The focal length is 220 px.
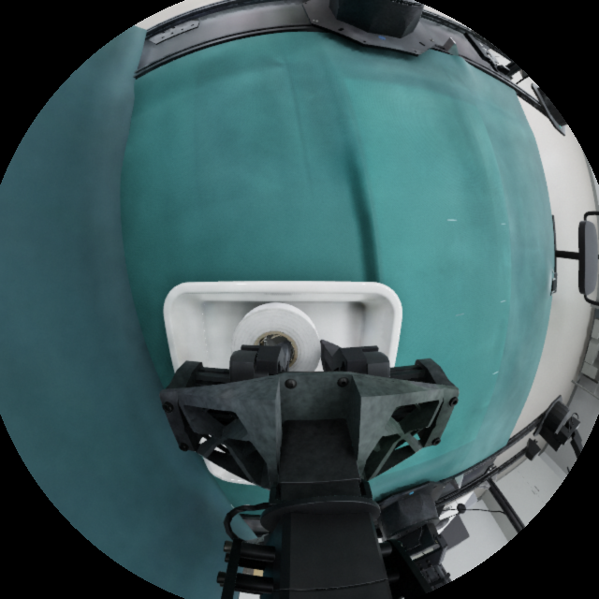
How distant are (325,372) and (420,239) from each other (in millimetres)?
188

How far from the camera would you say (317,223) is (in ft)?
0.689

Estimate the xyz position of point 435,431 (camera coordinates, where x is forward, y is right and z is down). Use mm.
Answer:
(88, 73, 71)

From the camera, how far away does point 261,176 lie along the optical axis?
0.657 ft

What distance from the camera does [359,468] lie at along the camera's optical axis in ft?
0.211

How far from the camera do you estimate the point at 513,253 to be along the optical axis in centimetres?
22.0

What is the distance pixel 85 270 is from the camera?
163mm

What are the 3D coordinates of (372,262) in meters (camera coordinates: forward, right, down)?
(0.210, 0.072, -0.037)

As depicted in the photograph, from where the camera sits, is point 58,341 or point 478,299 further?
point 478,299

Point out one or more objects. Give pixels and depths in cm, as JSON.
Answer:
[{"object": "white tape roll", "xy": [278, 319], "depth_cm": 17.4}]

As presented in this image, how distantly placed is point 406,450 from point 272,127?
29.9 centimetres

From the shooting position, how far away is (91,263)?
0.171m

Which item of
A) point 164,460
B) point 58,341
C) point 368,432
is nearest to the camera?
point 368,432

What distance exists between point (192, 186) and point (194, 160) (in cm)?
3.3

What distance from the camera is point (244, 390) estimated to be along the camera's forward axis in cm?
7.8

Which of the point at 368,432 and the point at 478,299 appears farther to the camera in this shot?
the point at 478,299

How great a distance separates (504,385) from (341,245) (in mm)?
416

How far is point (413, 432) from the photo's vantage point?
9.3 centimetres
